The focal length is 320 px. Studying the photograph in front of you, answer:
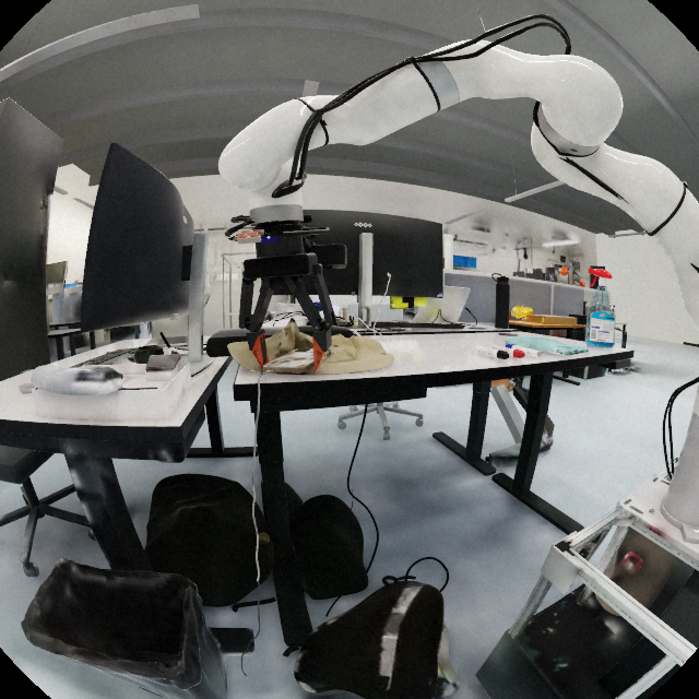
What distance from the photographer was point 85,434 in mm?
381

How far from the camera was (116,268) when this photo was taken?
487 mm

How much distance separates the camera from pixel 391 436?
6.816 ft

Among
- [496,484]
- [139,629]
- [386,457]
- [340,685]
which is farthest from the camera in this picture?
[386,457]

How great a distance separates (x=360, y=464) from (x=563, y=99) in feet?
5.754

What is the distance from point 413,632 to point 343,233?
4.339ft

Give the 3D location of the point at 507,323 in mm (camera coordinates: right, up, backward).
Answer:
(773, 126, -1417)

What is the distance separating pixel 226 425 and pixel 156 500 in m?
1.288

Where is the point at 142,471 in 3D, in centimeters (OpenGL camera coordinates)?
(-116.5, -68.6, -142.7)

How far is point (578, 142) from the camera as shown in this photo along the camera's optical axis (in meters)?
0.260

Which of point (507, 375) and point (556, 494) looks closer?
point (507, 375)

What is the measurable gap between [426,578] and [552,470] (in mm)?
1075

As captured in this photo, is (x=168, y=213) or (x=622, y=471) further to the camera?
(x=622, y=471)

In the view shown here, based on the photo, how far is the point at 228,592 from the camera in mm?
713

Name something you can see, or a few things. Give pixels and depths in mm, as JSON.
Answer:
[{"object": "striped rucksack", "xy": [406, 628], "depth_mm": 506}, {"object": "green towel", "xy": [557, 348], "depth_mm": 718}, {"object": "beige hat", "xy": [350, 360], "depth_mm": 630}, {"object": "waste bin", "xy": [142, 641], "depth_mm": 418}, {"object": "black monitor", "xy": [156, 243], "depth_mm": 609}]

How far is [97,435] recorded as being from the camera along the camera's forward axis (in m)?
0.388

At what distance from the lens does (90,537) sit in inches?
31.84

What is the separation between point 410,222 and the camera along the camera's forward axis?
1288mm
